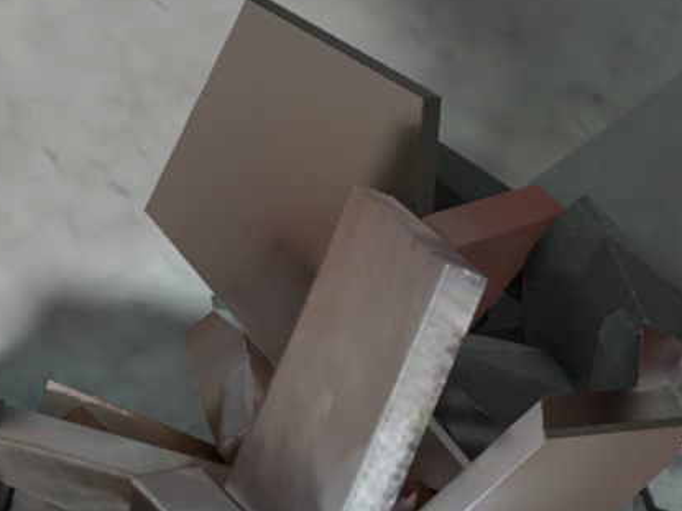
Question: Could you estimate how far the grey stone slab at <372, 337> is from the camera?
Answer: 1.53 metres.

Question: How far back from the lens is point <263, 237>?
Answer: 1.63 metres.

Question: Find the distance between point <531, 260> and the grey stone slab at <372, 337>.
Answer: 0.15 metres.

Question: How far away does point <531, 260> sit from the point where this was shot?
Answer: 1.66 metres.

Question: Give me the depth of point <253, 327>.
Answer: 1.63 metres.

Question: What's the camera's distance to point <441, 165>?
Answer: 1.68 metres.

Question: Distance of point <285, 285> from camera < 3.4 metres? Write 1 for yes and 0 for no.
Answer: 1

Question: How far is it from point <255, 15> over to point <199, 391>?
Answer: 0.15 metres.

